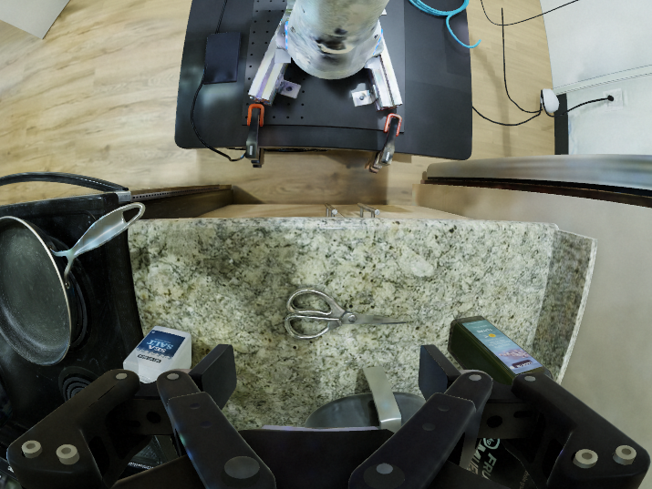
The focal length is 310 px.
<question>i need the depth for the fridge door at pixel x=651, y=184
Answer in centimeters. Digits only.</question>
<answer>29.7</answer>
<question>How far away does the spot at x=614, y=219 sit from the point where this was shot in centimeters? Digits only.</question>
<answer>36.8</answer>
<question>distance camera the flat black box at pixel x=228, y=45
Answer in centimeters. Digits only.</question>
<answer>49.0</answer>
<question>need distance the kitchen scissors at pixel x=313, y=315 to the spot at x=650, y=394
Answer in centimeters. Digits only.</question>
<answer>59.0</answer>
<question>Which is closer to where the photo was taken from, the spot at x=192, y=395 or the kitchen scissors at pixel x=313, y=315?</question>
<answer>spot at x=192, y=395</answer>
